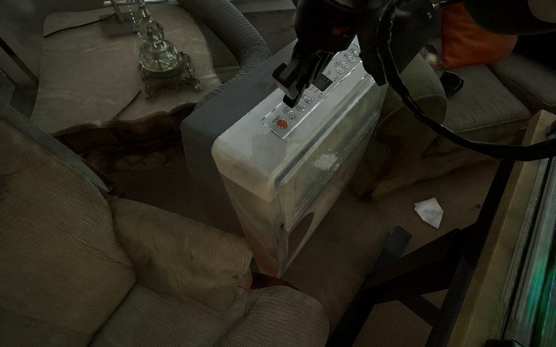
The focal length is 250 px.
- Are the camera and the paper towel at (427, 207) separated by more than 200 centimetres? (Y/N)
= N.
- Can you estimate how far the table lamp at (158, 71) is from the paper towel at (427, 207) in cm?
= 131.0
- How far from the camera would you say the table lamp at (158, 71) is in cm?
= 75.1
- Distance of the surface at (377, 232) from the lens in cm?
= 118.4
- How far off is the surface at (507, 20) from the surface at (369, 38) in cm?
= 9.6
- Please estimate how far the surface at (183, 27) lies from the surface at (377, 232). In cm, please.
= 122.6
